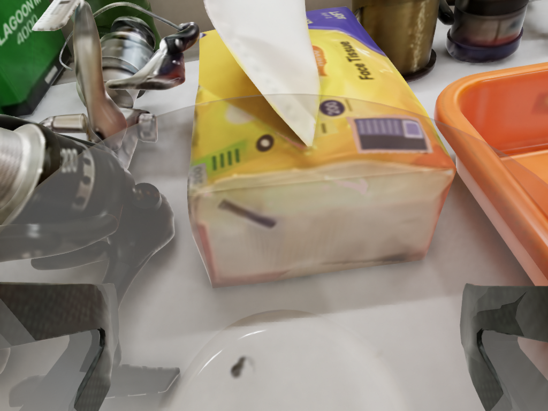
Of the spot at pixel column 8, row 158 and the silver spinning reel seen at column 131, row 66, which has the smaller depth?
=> the spot at pixel column 8, row 158
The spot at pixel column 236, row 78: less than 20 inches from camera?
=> yes
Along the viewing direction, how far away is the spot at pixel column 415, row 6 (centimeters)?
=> roughly 25 centimeters
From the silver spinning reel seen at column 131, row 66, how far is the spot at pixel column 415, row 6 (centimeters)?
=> roughly 20 centimeters
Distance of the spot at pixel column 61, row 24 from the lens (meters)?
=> roughly 0.16 meters
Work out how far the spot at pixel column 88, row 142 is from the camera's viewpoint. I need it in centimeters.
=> roughly 20 centimeters
